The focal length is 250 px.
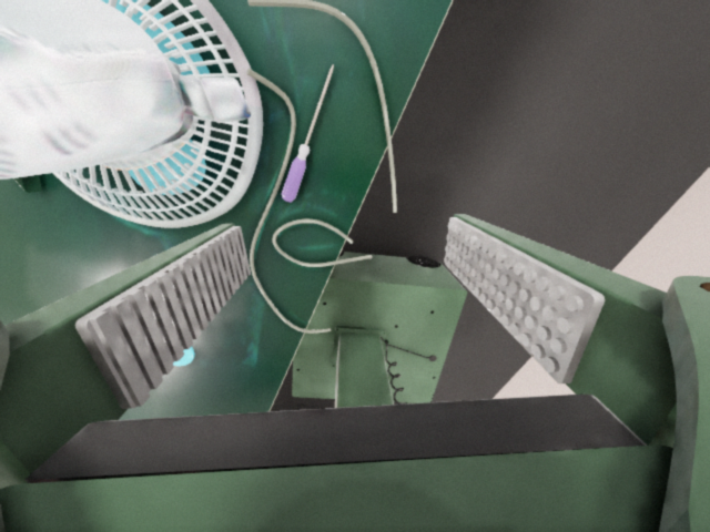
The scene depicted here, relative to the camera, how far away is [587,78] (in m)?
0.888

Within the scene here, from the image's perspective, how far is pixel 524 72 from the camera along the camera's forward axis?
34.44 inches

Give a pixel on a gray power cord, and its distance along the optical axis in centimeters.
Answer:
(262, 222), 29.7 centimeters

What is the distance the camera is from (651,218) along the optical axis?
1102mm

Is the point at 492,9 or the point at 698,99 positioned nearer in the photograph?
the point at 492,9

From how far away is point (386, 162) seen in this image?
974 mm

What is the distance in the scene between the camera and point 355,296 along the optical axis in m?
0.831

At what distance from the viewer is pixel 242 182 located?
259mm

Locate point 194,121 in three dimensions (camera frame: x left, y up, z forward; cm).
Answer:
(13.7, 12.4, 21.5)

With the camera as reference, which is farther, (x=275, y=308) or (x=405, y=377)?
(x=405, y=377)

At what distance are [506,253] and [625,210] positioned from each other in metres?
1.530

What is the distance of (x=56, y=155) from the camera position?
0.138 metres

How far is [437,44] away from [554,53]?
40.5 centimetres

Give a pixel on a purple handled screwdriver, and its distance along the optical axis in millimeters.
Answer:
[291, 193], 276 millimeters

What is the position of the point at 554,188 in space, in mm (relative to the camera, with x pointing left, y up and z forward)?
(-821, 318, 1036)

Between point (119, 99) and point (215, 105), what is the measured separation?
5.2 centimetres

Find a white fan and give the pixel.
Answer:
(59, 87)

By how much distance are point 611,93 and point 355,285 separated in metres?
1.158

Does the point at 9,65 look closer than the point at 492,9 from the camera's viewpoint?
Yes

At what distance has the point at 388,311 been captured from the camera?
85.9cm
